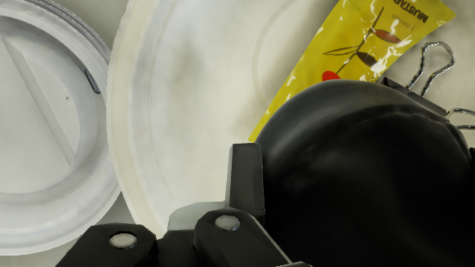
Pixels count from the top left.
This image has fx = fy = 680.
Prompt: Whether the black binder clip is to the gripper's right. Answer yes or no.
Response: yes

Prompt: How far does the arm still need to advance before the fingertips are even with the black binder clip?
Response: In the gripper's forward direction, the gap from the tips to the black binder clip measures 0.075 m.

